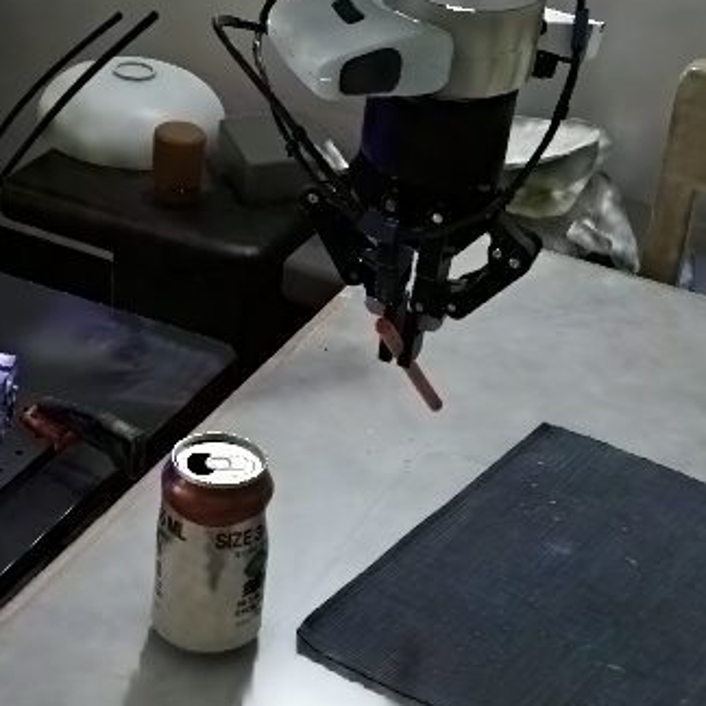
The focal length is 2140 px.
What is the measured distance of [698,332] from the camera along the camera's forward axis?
167.6 centimetres

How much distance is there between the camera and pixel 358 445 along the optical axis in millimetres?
1482

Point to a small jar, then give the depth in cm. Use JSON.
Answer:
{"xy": [188, 144], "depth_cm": 243.4}

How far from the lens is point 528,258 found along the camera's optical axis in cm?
110.3

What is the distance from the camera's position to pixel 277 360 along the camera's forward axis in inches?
61.97

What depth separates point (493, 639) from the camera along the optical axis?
129.8 centimetres

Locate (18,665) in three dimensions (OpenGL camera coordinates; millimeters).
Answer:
(-193, -180, -1239)

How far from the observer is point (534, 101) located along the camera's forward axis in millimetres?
2667

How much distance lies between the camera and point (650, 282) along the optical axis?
1.744 meters

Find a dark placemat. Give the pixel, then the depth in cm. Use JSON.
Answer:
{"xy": [604, 617], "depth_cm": 132.8}

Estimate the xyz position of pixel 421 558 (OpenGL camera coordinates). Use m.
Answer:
(0.044, -0.131, -1.366)

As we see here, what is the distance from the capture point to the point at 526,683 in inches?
49.72
